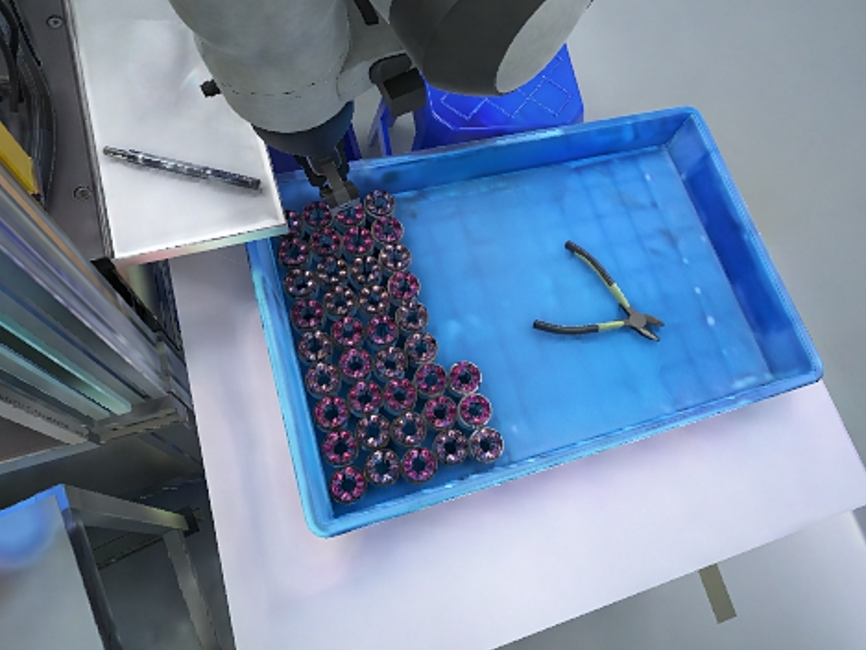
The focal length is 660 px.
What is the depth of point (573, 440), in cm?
71.3
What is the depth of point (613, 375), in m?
0.75
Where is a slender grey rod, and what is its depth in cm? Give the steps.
Position in the image: (191, 170)
Endpoints: (125, 155), (260, 185)
Apparent size = sqrt((260 - 125)^2 + (185 - 155)^2) = 138 px
True size: about 12.1 cm
Distance = focal length * true size / apparent size = 660 * 12.1 / 138 = 57.9 cm
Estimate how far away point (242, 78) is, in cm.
36.4
